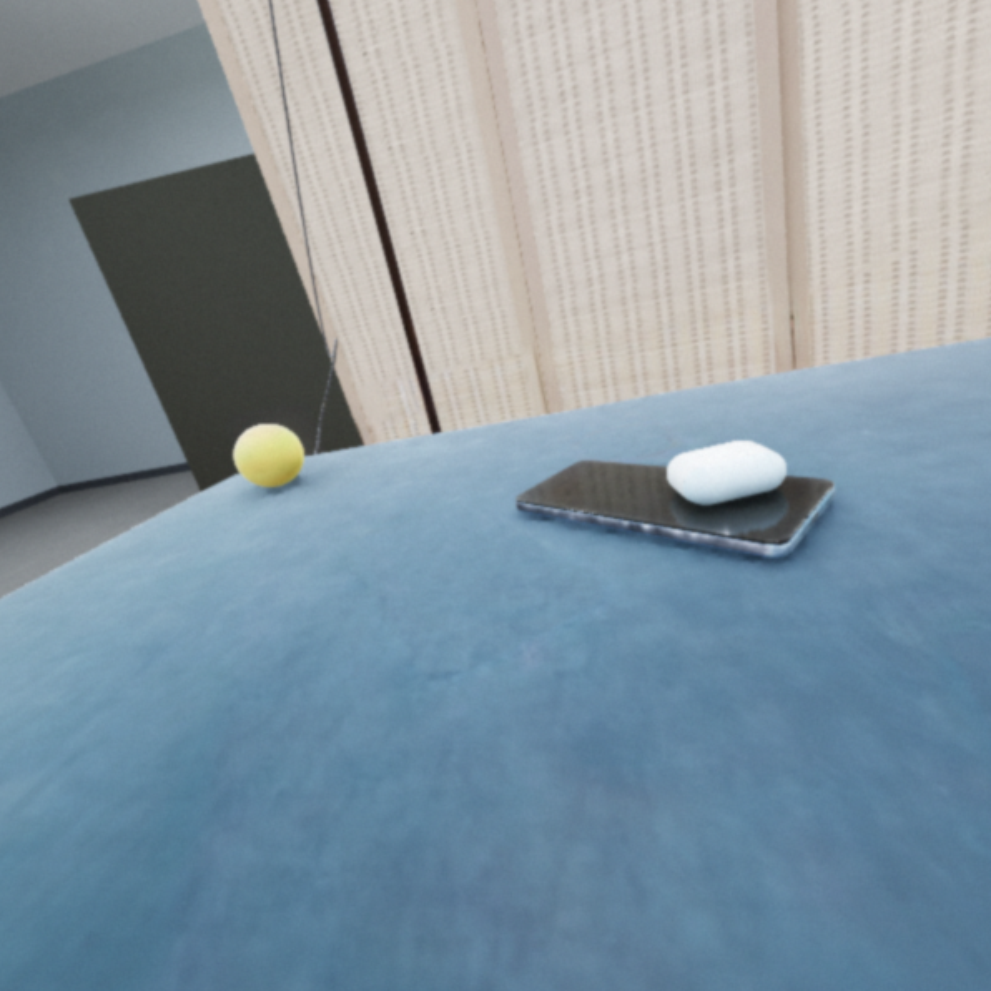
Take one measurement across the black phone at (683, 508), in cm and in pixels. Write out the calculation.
Actual span ≈ 16.5 cm
Endpoints: (517, 495), (816, 519)
Span in the image = √((816 - 517)² + (519 - 495)²) = 300 px
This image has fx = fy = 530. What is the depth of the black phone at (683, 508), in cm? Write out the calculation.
Distance = focal length · actual span / span in the image = 530 · 16.5 / 300 = 29.1 cm
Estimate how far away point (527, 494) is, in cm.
33.2
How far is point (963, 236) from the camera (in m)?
0.815
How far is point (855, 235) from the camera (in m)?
0.881
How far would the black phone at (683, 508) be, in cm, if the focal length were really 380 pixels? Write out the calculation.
Distance = focal length · actual span / span in the image = 380 · 16.5 / 300 = 20.9 cm
